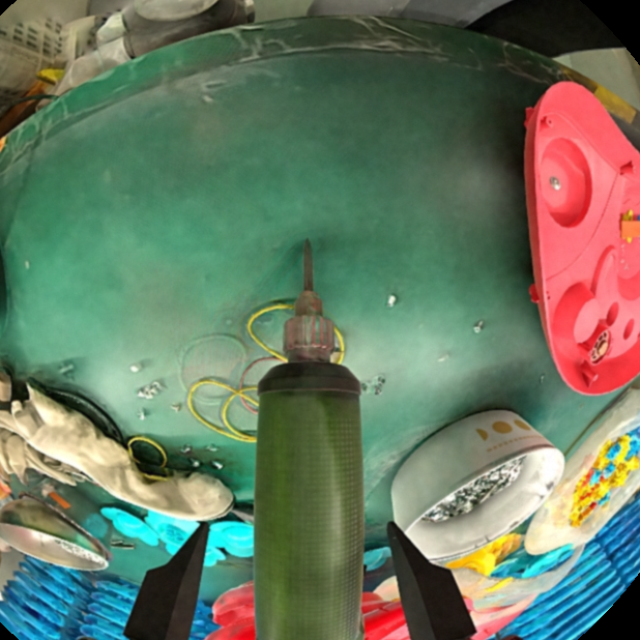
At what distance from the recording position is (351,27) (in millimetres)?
99

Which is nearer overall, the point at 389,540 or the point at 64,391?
the point at 389,540

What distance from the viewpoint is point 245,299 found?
15.0 centimetres

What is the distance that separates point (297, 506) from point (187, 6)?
496mm

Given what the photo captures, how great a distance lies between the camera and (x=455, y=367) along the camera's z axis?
0.174 meters

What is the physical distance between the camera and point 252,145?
0.401ft

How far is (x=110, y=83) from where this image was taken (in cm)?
9.7

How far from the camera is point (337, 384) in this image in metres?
0.095

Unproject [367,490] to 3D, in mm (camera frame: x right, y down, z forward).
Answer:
(41, 140, 212)

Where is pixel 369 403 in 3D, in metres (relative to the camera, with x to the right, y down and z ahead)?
(0.031, 0.052, 0.178)

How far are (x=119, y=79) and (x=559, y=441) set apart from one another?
1.551 feet

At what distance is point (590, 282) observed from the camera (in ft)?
0.476

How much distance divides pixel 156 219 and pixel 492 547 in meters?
0.503

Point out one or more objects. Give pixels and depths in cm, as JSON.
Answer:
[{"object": "beige rags", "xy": [62, 451], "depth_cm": 15.1}, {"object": "green electric screwdriver", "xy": [306, 467], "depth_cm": 8.2}, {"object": "red tray", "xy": [594, 306], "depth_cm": 13.5}]

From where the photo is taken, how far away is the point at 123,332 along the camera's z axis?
0.498 ft

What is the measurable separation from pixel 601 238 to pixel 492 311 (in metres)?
0.106

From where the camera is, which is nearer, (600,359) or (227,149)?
(227,149)

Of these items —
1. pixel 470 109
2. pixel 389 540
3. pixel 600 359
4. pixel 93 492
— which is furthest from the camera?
pixel 93 492
